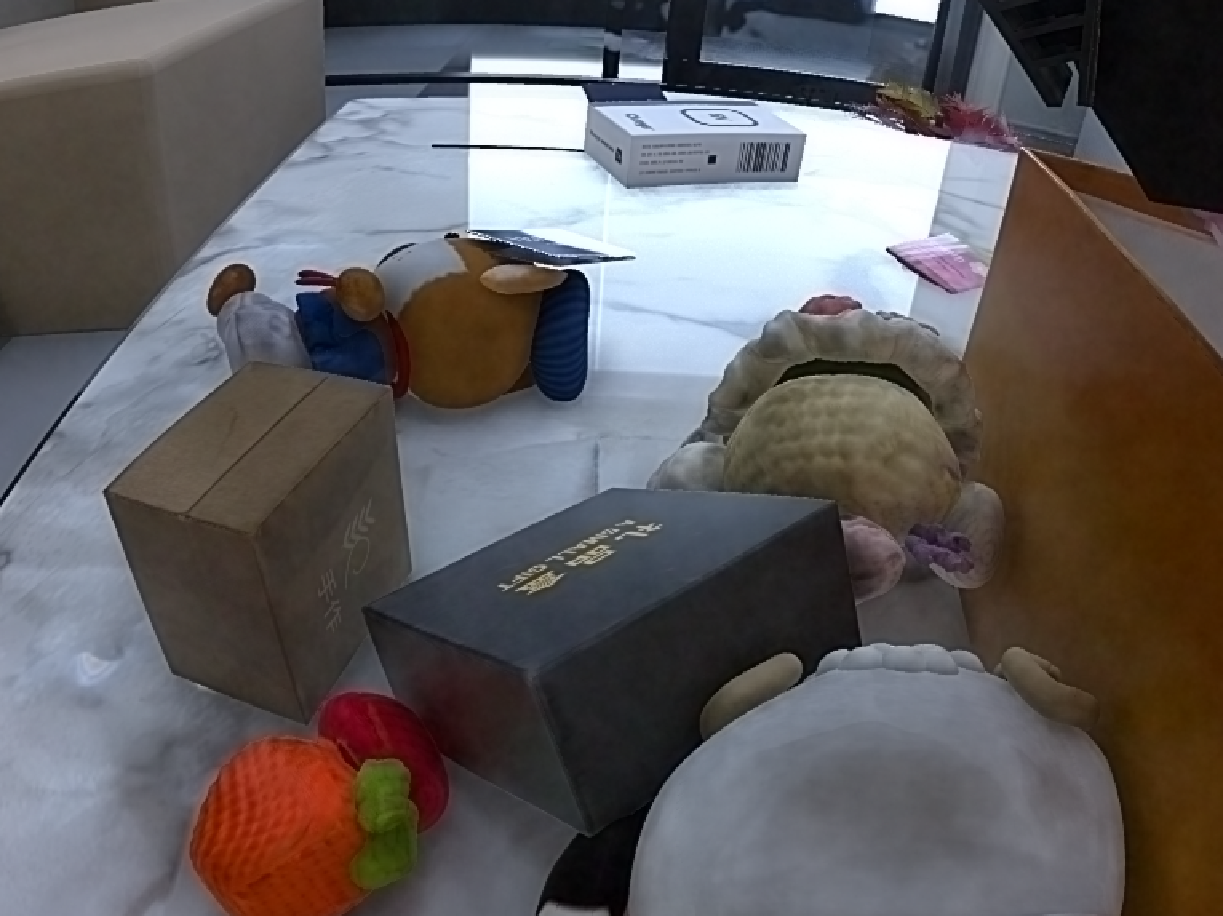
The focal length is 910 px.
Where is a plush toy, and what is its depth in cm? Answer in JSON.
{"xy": [814, 430], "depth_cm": 19.1}
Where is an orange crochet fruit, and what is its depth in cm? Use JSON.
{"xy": [322, 822], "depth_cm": 14.4}
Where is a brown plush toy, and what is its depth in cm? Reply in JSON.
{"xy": [472, 320], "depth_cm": 27.1}
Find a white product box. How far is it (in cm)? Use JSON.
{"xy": [720, 141], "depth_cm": 49.0}
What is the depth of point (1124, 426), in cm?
16.4
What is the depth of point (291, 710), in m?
0.192
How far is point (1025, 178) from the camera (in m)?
0.229
